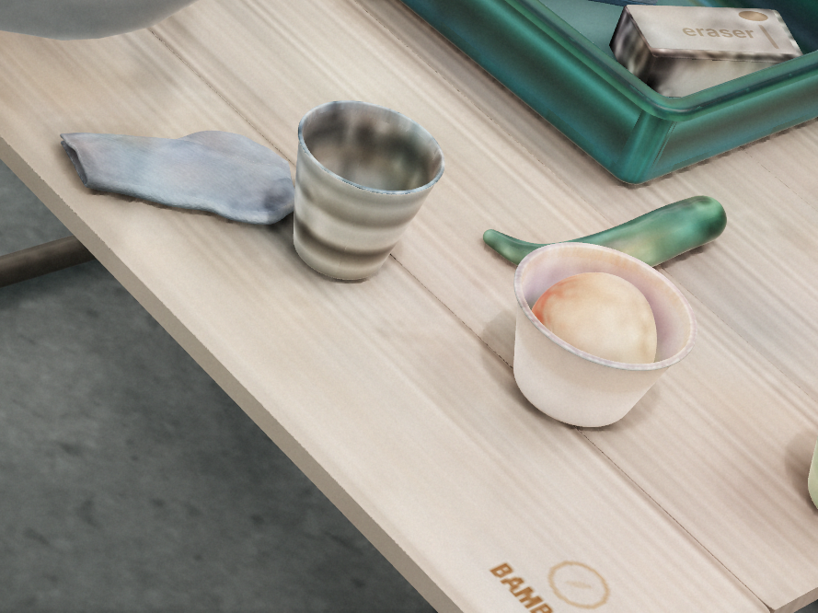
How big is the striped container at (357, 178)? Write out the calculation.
Actual size ~ 9.3 cm
Edges: (364, 277), (374, 104)
Size in the image = sqrt((374 - 364)**2 + (277 - 104)**2) = 173 px
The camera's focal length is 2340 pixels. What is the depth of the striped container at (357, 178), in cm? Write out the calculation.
Distance from the camera = focal length * actual size / size in the image = 2340 * 9.3 / 173 = 125.8 cm
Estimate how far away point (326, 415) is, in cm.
115.7
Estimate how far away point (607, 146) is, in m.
1.379
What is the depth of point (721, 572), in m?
1.143
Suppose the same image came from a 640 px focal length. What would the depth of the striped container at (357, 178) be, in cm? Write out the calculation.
Distance from the camera = focal length * actual size / size in the image = 640 * 9.3 / 173 = 34.4 cm
